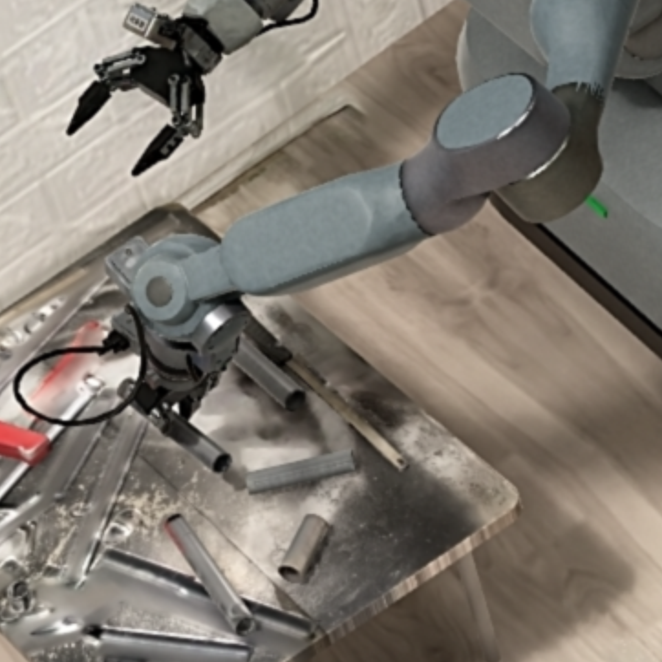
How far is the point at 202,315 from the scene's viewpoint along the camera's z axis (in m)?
4.05

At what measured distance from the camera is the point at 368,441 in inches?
172.06

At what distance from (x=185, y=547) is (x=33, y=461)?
218mm

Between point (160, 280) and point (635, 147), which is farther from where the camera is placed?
point (635, 147)

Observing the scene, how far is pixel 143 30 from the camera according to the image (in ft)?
14.73

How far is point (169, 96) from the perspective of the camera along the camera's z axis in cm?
452.1

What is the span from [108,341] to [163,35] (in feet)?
1.25

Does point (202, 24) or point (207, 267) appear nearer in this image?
point (207, 267)

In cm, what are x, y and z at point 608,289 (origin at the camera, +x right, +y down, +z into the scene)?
(27.7, -4.1, 465.5)

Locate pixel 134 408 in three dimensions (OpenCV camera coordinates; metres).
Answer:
(-0.186, 0.073, 4.384)

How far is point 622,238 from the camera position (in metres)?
4.55

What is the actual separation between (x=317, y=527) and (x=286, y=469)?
0.09 metres

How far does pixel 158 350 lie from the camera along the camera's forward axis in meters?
4.13

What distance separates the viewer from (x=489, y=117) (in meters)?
3.88

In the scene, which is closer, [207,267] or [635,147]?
[207,267]

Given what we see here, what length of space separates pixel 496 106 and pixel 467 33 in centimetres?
86.5

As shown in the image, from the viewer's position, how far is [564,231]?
468.7 centimetres

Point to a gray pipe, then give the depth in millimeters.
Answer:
(203, 450), 4311 millimeters
